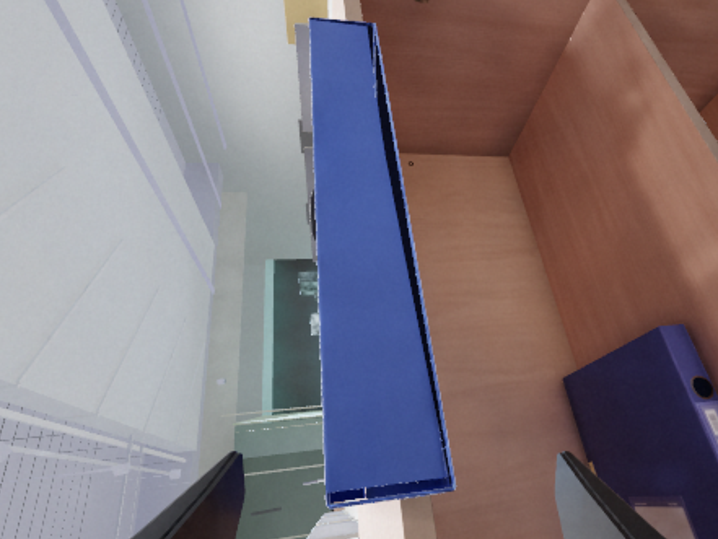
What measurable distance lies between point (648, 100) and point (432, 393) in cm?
60.3

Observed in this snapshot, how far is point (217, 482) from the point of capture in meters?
0.080

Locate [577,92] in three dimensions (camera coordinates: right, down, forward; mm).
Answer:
(382, -303, 667)

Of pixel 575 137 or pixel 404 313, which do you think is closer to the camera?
pixel 404 313

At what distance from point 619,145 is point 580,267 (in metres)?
0.201

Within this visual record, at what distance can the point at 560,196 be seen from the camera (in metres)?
0.710

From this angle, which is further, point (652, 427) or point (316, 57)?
point (652, 427)

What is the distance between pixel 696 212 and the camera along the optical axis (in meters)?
0.436

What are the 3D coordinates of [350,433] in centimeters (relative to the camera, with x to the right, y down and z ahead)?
(-0.2, 4.9, 11.4)

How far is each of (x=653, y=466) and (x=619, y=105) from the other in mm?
512

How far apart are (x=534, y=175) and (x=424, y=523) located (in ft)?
2.523

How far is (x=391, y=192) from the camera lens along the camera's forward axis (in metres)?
0.166

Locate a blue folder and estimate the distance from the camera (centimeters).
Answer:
(354,181), 16.8 centimeters

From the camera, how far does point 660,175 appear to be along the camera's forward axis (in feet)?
1.606

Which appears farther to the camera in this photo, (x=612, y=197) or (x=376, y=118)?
(x=612, y=197)

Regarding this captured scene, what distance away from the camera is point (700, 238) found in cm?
42.8

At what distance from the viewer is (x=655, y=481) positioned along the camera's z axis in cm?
43.9

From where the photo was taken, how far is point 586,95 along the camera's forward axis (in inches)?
25.23
